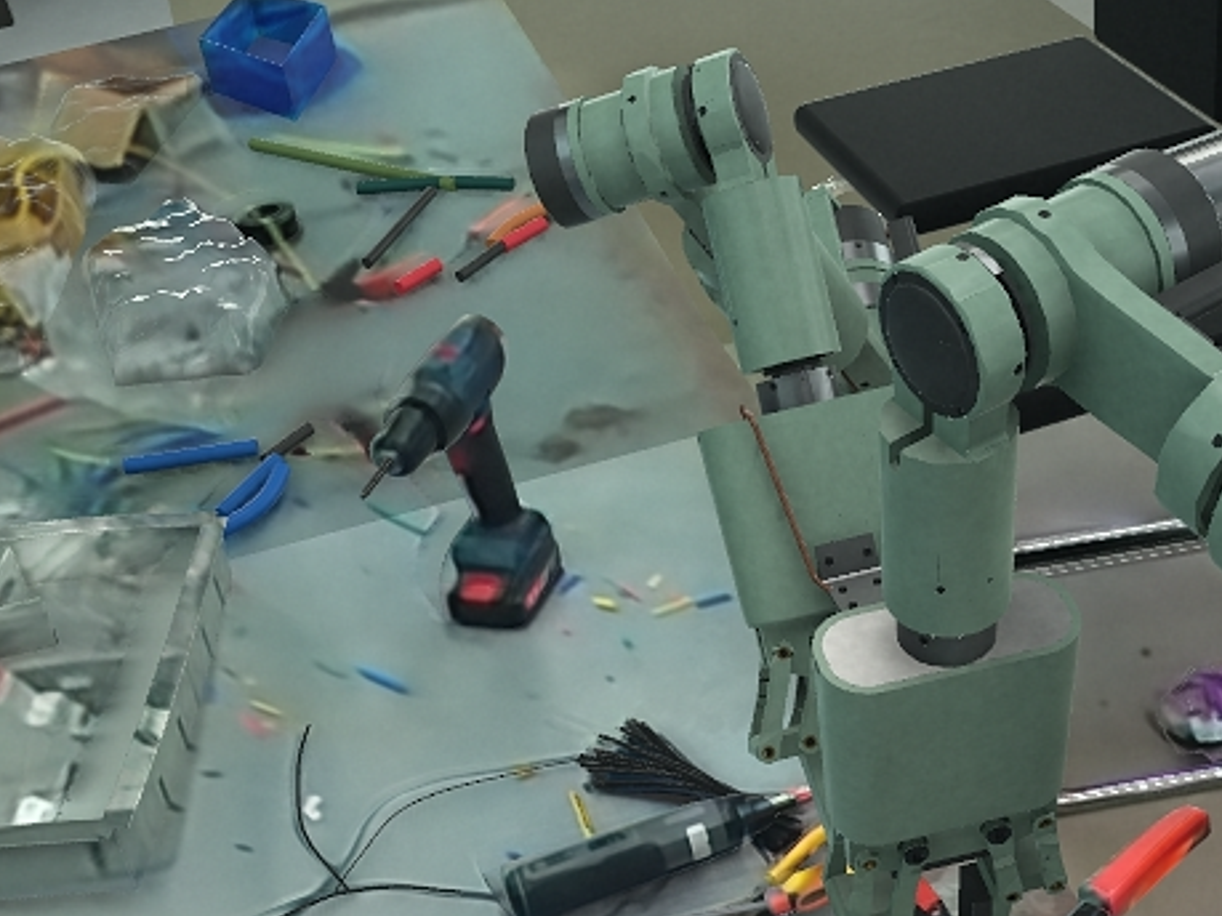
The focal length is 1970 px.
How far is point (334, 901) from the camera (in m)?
1.288
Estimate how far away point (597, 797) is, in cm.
133.3
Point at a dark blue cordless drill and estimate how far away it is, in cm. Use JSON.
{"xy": [488, 573], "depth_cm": 149.1}
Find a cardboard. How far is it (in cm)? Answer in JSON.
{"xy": [107, 139], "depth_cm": 241.3}
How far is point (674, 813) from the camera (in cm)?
125.7
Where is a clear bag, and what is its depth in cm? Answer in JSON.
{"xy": [153, 299], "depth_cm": 196.5}
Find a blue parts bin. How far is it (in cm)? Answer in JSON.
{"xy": [280, 81], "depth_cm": 241.1}
